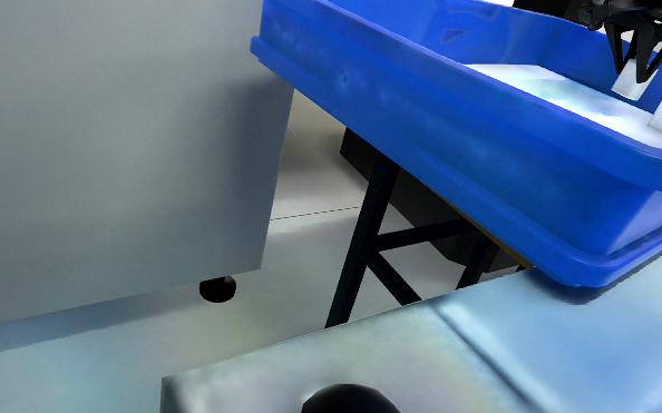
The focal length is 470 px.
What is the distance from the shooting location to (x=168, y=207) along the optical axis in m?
0.638

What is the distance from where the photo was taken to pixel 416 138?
0.338m

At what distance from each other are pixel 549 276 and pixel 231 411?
200 millimetres

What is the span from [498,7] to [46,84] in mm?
605

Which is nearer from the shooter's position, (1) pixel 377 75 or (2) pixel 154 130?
(1) pixel 377 75

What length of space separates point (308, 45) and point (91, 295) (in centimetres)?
47.3

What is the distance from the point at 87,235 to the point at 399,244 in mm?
403

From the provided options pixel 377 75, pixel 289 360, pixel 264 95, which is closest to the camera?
pixel 289 360

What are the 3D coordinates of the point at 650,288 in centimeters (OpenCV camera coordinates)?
(20.7, 5.4, 30.1)

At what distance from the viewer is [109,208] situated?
594 mm

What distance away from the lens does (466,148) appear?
1.002ft

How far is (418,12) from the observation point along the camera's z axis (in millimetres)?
605

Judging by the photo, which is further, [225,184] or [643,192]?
[225,184]

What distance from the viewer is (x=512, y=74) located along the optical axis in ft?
2.374

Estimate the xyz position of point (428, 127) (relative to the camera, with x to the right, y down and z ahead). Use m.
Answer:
(0.068, -0.056, 0.327)

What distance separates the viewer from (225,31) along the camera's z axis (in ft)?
1.775

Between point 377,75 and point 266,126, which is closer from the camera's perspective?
point 377,75

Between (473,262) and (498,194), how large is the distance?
1.765 feet

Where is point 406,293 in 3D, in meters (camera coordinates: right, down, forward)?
(0.086, 0.100, 0.537)

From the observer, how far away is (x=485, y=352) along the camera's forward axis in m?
0.221

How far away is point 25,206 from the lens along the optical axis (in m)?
0.540

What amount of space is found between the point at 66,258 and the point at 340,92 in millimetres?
434

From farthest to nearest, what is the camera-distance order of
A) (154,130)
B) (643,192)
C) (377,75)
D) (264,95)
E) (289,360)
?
(264,95) > (154,130) > (377,75) > (643,192) > (289,360)
